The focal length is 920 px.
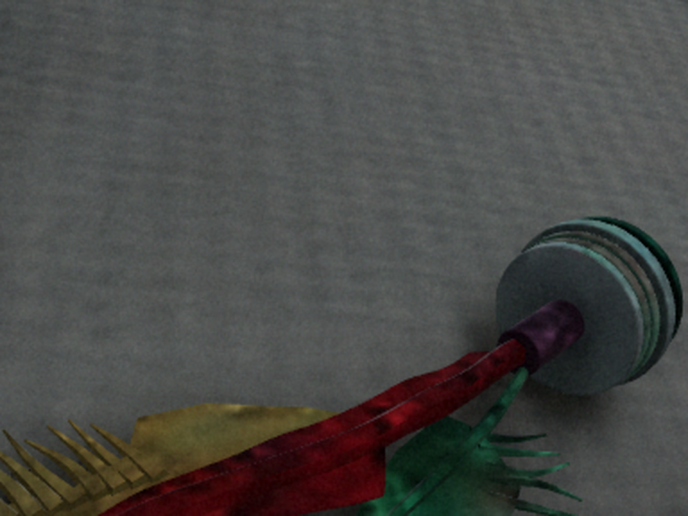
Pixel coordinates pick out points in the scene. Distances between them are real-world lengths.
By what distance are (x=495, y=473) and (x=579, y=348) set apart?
43 mm

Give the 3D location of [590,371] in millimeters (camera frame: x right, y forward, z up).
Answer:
(51, 188, -24)

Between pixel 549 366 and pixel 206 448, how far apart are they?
0.249 feet

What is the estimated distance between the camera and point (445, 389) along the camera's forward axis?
15.7cm

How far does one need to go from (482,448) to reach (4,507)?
0.08 meters

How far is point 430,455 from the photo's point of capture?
0.516ft

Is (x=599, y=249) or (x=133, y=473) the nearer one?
(x=133, y=473)

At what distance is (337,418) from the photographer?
0.492 feet

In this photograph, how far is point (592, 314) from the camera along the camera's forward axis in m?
0.18

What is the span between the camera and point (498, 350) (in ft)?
0.56

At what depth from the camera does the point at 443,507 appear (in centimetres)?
14.8

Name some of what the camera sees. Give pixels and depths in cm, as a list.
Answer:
- feather shuttlecock (615,316): 18.0 cm

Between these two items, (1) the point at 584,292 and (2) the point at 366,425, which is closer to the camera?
(2) the point at 366,425

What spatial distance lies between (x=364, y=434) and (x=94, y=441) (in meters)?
0.05

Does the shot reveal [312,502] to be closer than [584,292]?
Yes

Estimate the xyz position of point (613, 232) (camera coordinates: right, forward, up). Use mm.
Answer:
(55, 187, 5)

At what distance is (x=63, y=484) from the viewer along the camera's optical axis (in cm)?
15.0

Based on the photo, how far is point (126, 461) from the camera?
15.7 cm
